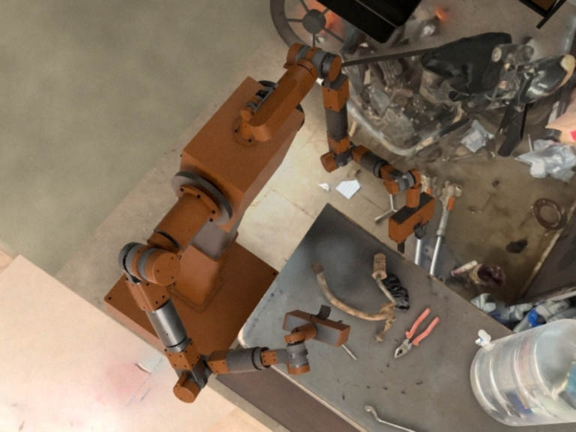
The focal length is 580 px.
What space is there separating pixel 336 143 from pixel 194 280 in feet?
2.767

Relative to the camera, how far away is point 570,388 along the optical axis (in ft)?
4.859

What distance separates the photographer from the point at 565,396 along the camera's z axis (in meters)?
1.487

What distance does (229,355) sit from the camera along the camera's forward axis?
4.773ft

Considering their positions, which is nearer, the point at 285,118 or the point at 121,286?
the point at 285,118

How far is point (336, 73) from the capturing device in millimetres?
1592

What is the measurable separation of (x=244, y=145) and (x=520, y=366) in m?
0.984

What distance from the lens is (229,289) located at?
259.9cm

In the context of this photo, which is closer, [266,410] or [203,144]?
[203,144]

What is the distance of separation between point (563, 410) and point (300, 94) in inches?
42.04

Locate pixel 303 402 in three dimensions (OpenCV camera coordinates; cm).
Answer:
(5.5, 67.0, 208.0)

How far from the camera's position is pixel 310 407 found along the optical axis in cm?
207.9

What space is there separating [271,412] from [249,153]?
5.311 feet

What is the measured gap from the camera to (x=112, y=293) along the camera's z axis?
2.472 metres

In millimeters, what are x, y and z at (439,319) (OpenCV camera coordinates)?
(500, 344, 1914)

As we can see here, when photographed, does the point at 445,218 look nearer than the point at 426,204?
No

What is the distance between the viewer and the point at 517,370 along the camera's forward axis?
5.295ft
